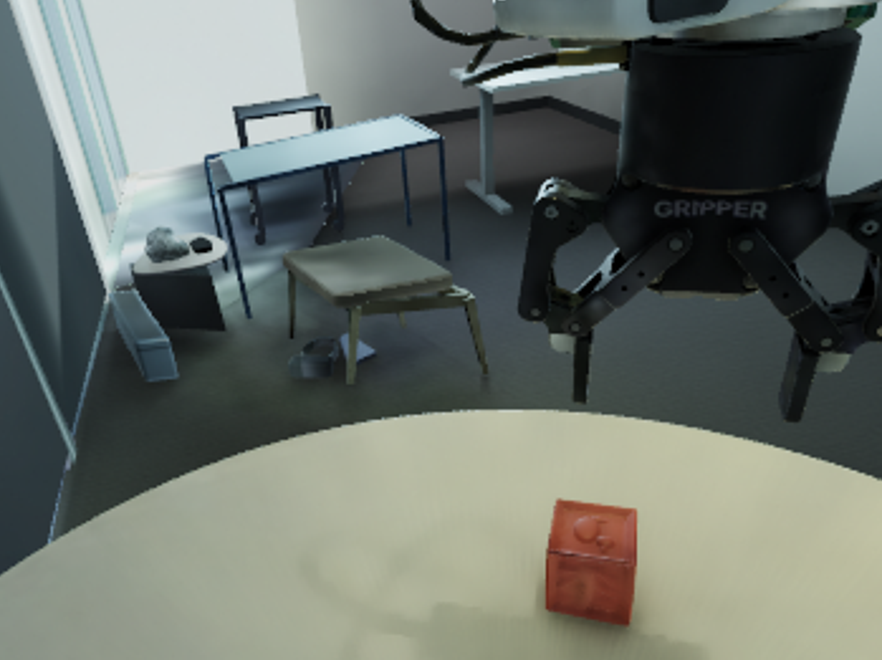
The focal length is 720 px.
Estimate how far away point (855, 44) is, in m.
0.240
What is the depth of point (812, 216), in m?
0.278
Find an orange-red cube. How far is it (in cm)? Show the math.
Pixel: (592, 550)
Opposite edges: (584, 616), (599, 503)
Size in the image = sqrt((599 - 584)^2 + (616 - 503)^2) = 114 px
True size ≈ 7.6 cm
Depth = focal length * true size / size in the image = 720 * 7.6 / 114 = 48.0 cm
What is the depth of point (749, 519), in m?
0.547
